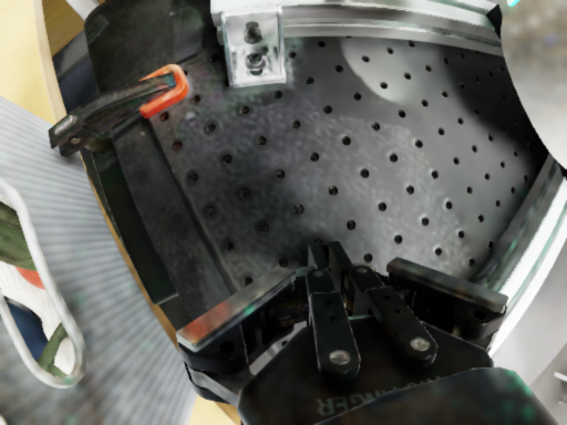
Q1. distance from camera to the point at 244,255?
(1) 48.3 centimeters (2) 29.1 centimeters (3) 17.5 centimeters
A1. 3

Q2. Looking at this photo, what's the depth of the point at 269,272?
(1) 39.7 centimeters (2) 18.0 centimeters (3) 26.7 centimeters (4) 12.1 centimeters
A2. 4

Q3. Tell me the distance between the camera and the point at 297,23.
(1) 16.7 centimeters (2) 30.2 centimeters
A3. 1

